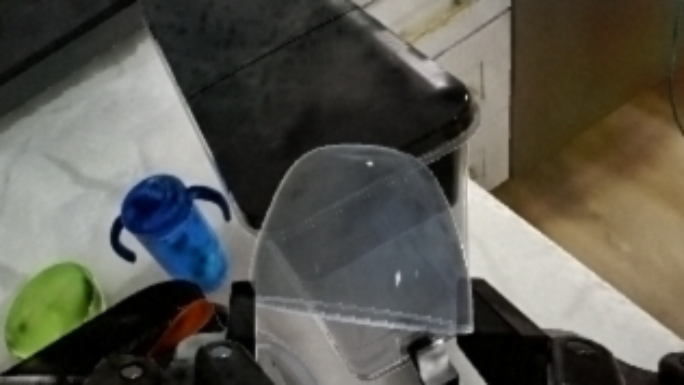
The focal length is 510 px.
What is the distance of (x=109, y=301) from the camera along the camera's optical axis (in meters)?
0.539

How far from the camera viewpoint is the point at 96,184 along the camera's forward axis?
65.3 centimetres

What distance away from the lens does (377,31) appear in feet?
1.016

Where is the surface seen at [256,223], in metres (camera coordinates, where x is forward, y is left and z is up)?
(0.250, 0.044, -0.015)

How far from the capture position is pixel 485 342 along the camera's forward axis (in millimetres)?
151

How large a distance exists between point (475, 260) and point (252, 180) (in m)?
0.296

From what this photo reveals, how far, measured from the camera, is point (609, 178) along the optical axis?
1617 millimetres

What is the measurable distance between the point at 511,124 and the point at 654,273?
474 mm

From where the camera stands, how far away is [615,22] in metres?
1.332

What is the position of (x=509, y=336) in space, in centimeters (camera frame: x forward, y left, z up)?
(13.8, -3.6, -3.2)

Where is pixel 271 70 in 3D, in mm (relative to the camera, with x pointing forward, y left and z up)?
(307, 46, 76)

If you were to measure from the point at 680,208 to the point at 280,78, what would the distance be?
149.4cm

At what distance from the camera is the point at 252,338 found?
0.122 meters

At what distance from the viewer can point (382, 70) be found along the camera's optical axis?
11.32 inches

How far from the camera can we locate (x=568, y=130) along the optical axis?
1533mm

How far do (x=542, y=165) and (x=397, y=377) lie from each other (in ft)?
4.417
